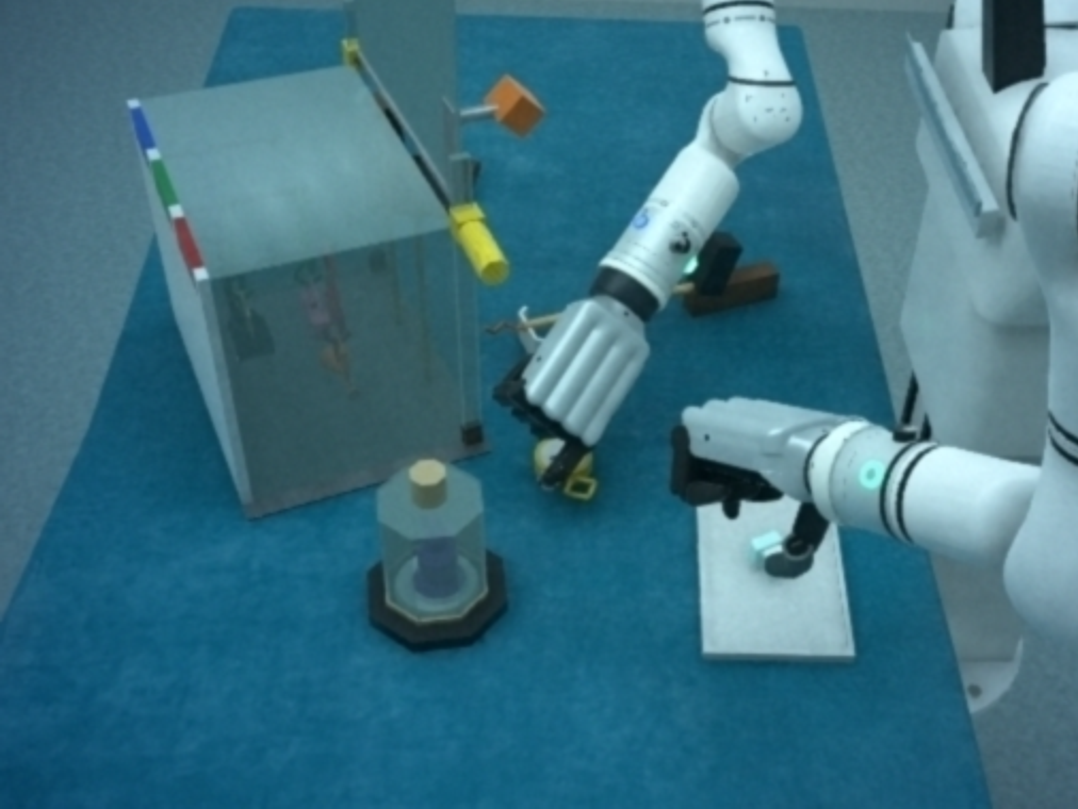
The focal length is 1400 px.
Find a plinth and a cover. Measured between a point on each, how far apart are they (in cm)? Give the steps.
Plinth: pixel (433, 637), depth ≈ 99.0 cm
Cover: pixel (431, 520), depth ≈ 95.3 cm
Gap in the image plane ≈ 8.7 cm
Depth gap = 99.0 - 95.3 = 3.7 cm
Total distance = sqrt(gap in the image plane^2 + depth gap^2) = sqrt(8.7^2 + 3.7^2) = 9.5 cm
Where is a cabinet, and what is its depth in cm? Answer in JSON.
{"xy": [378, 282], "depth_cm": 101.4}
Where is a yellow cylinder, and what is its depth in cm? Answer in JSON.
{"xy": [486, 250], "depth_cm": 96.9}
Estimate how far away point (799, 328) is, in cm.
130.4
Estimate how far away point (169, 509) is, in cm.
108.3
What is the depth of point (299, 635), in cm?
100.0
